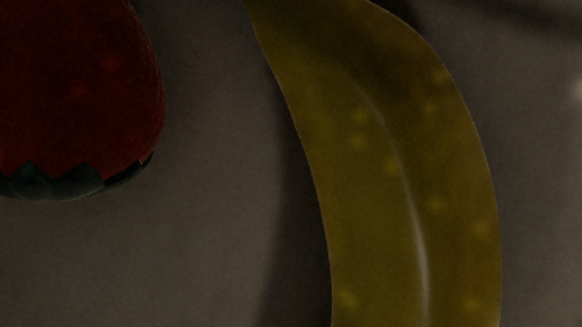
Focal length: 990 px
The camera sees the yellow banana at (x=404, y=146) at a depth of 185 millimetres.
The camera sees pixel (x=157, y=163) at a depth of 224 millimetres.
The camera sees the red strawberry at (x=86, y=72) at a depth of 183 millimetres.
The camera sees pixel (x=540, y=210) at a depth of 223 millimetres.
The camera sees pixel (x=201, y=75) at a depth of 218 millimetres.
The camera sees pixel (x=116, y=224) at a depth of 228 millimetres.
